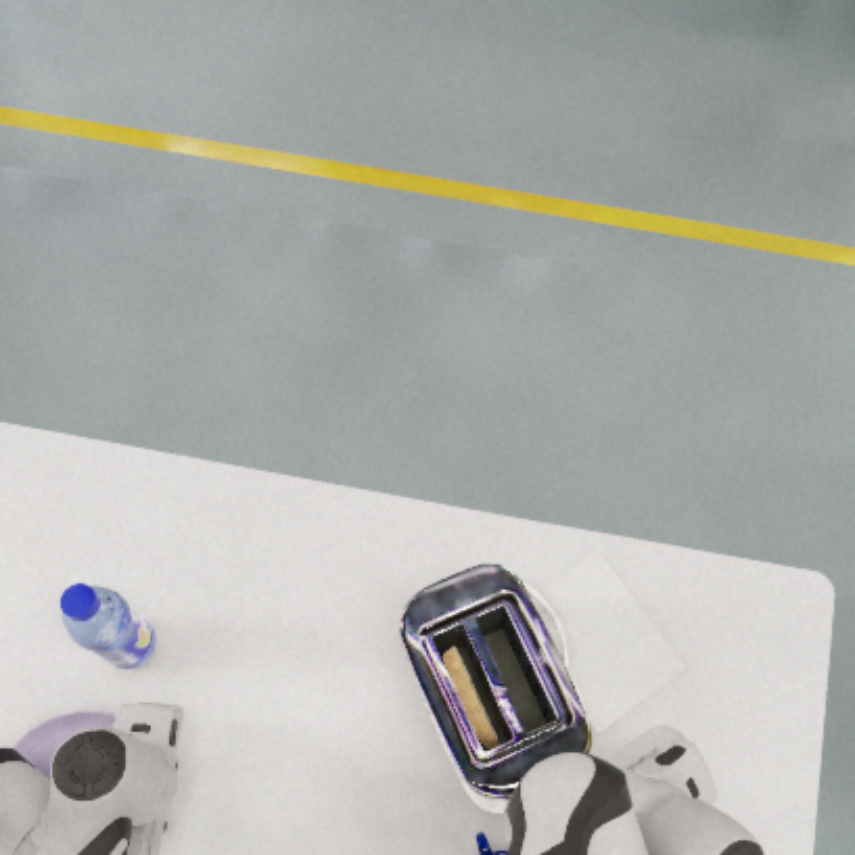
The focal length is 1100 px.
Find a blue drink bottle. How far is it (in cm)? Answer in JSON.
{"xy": [132, 636], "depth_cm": 133.2}
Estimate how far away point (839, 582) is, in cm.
214.3
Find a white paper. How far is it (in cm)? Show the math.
Pixel: (605, 611)
Edges: (554, 582), (641, 700)
Size in the image = √((641 - 554)² + (700 - 582)²) = 147 px
Actual size ≈ 18.9 cm
Depth = focal length · actual size / size in the image = 1100 · 18.9 / 147 = 141.4 cm
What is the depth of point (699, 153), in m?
2.503
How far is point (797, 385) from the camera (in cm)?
229.4
